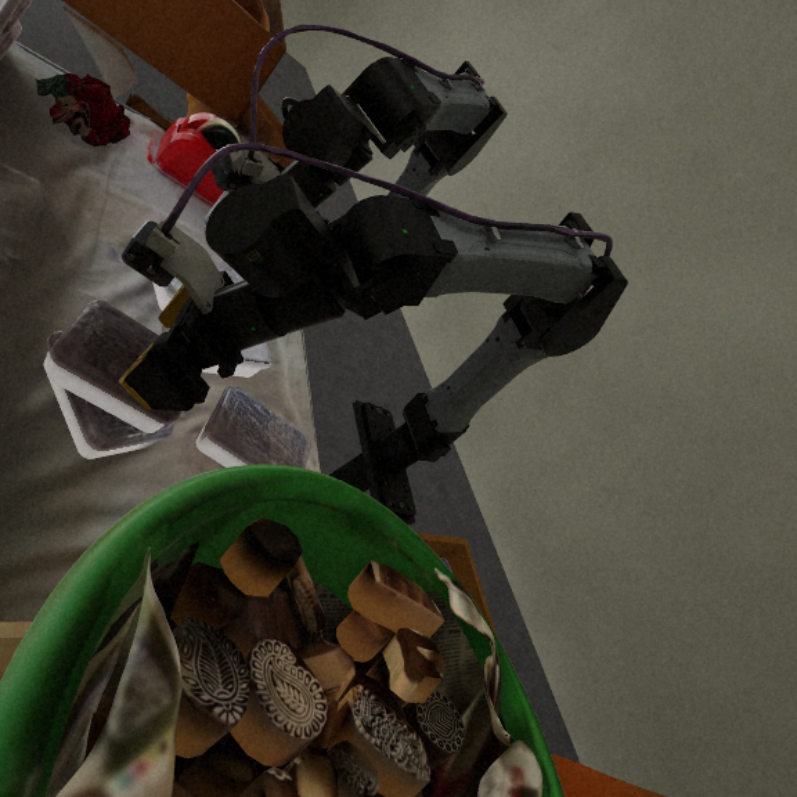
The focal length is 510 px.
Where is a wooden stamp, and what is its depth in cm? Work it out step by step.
Pixel: (407, 669)
Opposite edges: (387, 645), (437, 685)
Size in pixels = sqrt((437 - 387)^2 + (685 - 645)^2) = 64 px
Real size ≈ 4.9 cm
Distance = focal length * real size / size in pixels = 510 * 4.9 / 64 = 39.0 cm
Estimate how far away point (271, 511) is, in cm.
36.9
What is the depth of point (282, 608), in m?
0.36
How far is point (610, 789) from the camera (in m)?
0.49
